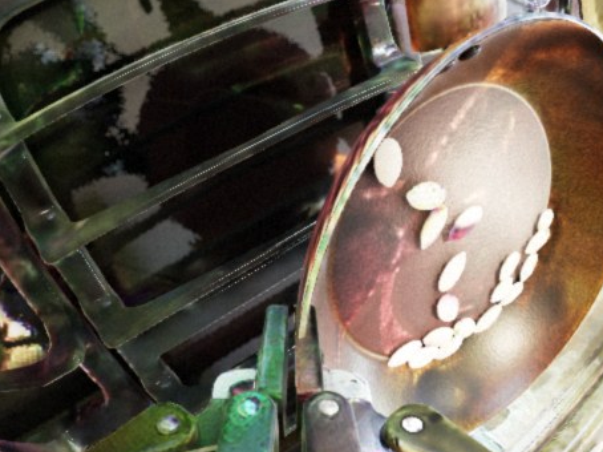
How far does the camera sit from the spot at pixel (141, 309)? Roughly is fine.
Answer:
8 inches or so.
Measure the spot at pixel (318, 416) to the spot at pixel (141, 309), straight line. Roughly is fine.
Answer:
Best guess: 5 inches.
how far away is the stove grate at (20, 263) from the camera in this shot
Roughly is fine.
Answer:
It's roughly 7 inches from the lens.
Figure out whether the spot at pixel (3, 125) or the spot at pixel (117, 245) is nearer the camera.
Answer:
The spot at pixel (3, 125) is in front.
